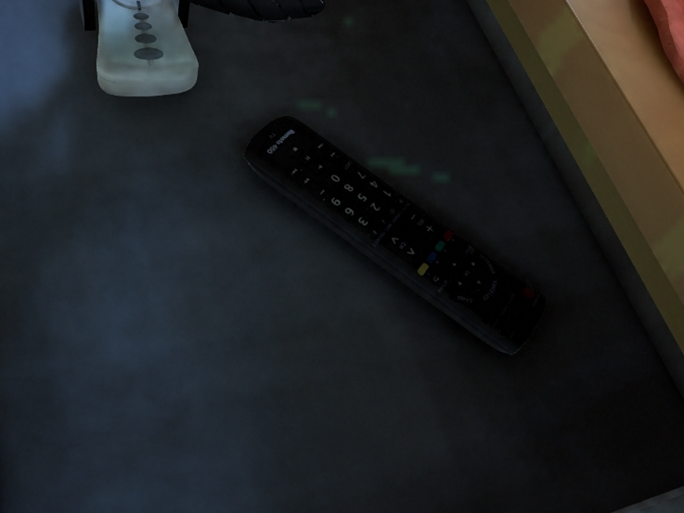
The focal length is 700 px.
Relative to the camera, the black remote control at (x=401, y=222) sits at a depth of 44.3 cm.
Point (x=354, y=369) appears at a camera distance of 41.2 cm.
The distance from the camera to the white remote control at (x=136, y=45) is 43.2 cm.
